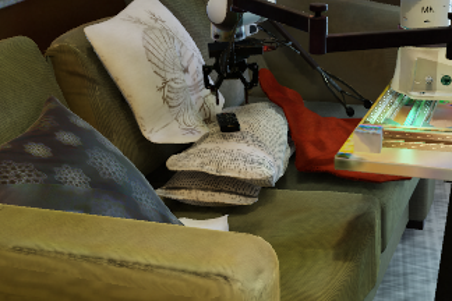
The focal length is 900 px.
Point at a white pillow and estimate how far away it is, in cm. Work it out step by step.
Position in the image: (170, 92)
Edge pixels: (123, 10), (198, 139)
Apparent size = √((198 − 123)² + (139 − 10)²) = 149 px
Physical size ≈ 39.6 cm
Distance from the camera = focal length × physical size ÷ apparent size = 900 × 39.6 ÷ 149 = 239.2 cm
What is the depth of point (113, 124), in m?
2.191
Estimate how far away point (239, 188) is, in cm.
220.5
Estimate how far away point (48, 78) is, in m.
2.075
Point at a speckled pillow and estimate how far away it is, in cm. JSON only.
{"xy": [260, 160], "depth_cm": 219.2}
